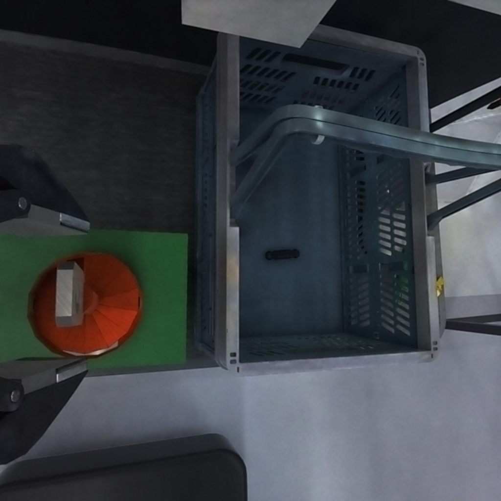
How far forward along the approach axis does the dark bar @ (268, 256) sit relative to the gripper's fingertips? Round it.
30 cm.
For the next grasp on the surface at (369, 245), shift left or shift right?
Right.
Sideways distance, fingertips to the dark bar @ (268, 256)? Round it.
7 cm to the right.
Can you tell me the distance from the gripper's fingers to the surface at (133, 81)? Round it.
35 cm.
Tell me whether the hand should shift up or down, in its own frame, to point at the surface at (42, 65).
Up.
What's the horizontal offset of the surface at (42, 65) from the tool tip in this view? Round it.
16 cm to the left.
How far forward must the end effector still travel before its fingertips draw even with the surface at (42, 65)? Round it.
21 cm.
